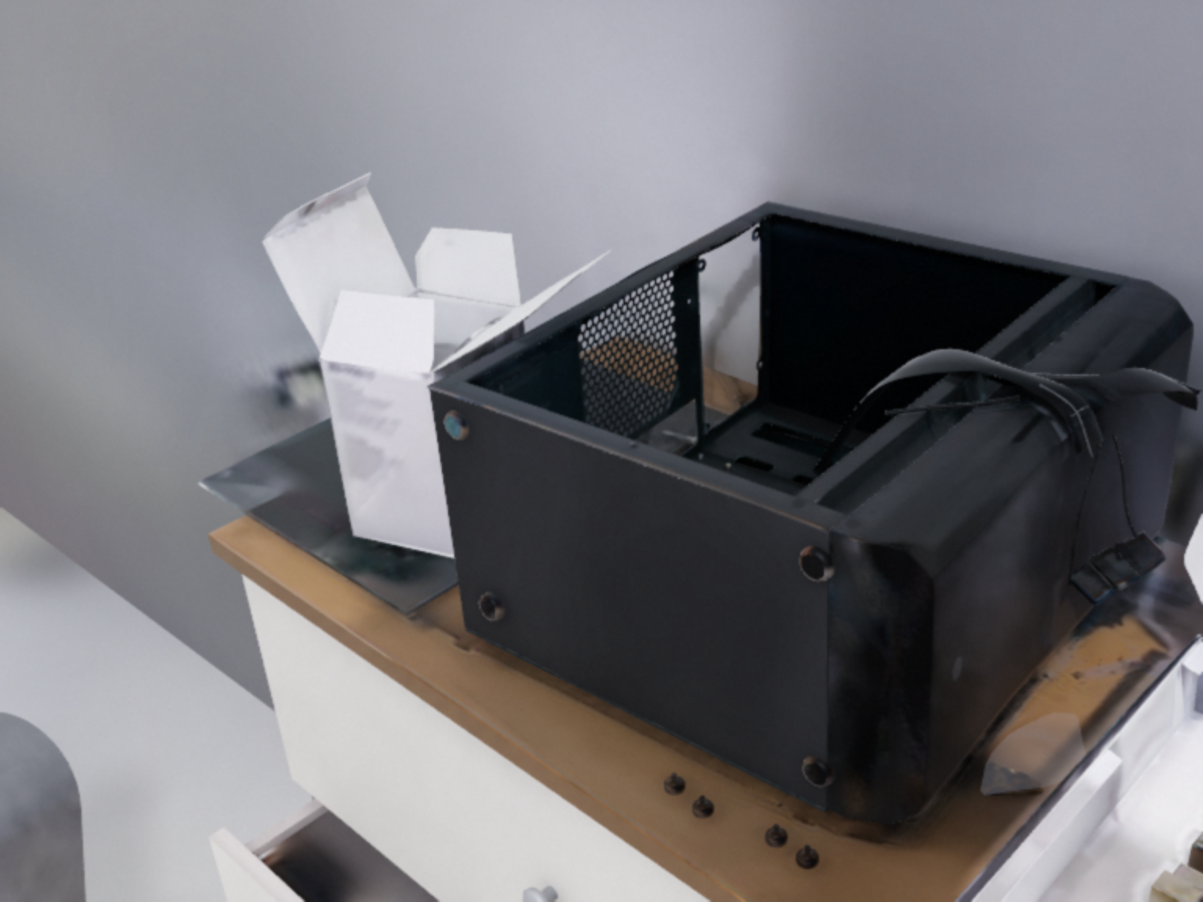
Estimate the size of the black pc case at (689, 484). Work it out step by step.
True span ≈ 39.6 cm
Edge pixels: (435, 431), (1141, 579)
Span in pixels = √((1141 - 435)² + (579 - 431)²) = 721 px
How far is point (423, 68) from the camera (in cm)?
133.0
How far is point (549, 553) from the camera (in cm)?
80.2
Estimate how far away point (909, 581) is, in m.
0.644
